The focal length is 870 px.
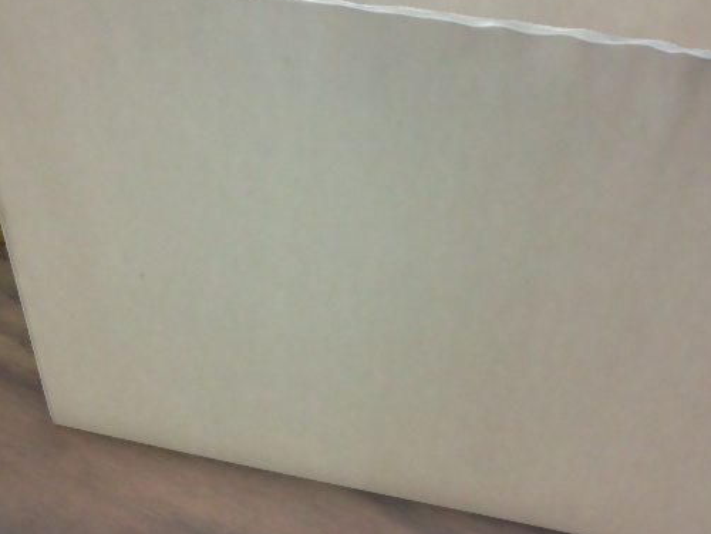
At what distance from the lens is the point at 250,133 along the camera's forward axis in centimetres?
12.1

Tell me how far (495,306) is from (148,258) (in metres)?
0.056

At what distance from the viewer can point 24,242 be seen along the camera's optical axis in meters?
0.145

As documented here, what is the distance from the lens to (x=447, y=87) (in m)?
0.110

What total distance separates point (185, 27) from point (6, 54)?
29 millimetres

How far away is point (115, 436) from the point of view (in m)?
0.177

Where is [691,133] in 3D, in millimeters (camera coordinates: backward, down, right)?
(-109, -16, 41)

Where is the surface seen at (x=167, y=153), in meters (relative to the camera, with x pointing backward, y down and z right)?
(-0.126, -0.017, -0.028)

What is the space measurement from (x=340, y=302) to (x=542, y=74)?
0.164ft

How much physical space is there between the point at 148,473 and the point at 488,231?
90 mm

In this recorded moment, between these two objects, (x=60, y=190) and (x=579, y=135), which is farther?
(x=60, y=190)

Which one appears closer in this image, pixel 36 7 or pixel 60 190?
pixel 36 7

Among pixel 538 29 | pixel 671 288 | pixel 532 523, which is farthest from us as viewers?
pixel 532 523

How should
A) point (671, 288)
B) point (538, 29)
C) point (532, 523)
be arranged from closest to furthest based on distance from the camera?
point (538, 29)
point (671, 288)
point (532, 523)

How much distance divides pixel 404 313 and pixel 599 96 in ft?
0.154

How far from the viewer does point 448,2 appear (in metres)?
0.243

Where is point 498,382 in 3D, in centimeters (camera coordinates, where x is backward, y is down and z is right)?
(-14.4, 1.9, 2.3)

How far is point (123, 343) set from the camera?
0.157 m

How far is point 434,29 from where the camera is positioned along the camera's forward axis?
4.15 inches

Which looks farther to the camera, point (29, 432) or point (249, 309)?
point (29, 432)

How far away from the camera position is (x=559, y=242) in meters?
0.123

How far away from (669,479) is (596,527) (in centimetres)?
2.0

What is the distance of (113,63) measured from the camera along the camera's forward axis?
11.8 cm
